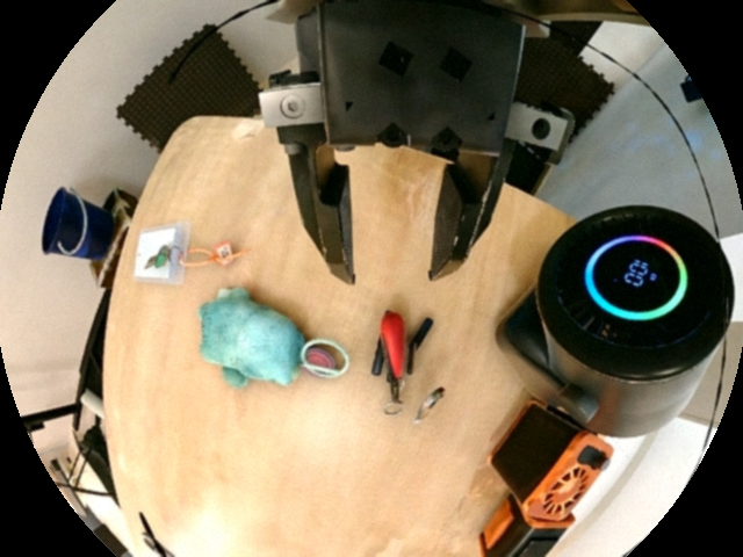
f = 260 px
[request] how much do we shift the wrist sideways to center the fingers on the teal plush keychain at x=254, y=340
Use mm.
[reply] left: 101 mm
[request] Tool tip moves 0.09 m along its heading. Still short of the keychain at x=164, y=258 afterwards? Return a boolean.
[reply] false
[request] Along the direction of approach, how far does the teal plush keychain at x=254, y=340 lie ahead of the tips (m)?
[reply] 0.077 m
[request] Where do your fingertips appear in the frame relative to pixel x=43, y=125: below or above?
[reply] below
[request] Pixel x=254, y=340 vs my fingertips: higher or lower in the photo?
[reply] lower
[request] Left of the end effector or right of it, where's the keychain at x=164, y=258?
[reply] left
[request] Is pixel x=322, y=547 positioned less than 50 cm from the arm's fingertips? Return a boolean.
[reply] true
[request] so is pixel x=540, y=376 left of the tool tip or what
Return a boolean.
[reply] false
